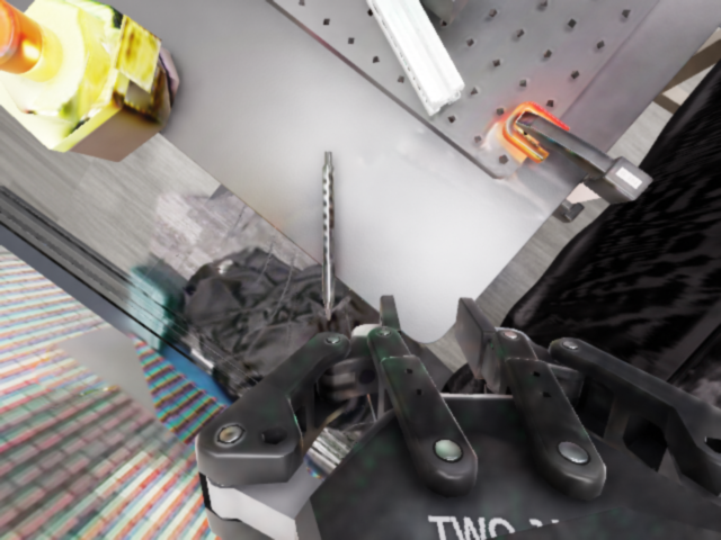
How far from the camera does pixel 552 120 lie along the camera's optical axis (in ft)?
0.808

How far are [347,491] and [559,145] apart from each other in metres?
0.253

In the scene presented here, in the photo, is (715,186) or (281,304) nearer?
(715,186)

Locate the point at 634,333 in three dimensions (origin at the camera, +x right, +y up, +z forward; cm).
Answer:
(23.1, -5.4, 28.7)

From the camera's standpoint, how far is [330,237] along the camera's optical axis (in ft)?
0.950

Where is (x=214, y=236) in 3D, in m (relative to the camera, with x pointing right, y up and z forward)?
(-0.521, 0.119, 1.218)

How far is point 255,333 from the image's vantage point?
123.1cm

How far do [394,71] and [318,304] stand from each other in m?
0.977

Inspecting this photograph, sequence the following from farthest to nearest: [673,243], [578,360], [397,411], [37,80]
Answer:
[673,243], [37,80], [578,360], [397,411]

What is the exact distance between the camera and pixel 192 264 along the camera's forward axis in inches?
48.58

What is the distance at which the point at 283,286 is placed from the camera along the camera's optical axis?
3.936 feet

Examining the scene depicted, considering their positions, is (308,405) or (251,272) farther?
(251,272)

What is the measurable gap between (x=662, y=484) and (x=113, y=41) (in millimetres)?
363

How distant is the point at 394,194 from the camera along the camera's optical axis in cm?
28.9

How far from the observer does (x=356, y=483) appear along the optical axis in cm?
6.9

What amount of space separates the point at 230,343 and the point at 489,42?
1197 millimetres

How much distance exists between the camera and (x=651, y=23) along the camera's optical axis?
251 mm

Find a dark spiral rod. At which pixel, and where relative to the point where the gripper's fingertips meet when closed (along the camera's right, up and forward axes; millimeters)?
(327, 168), offset (-60, 107, 113)
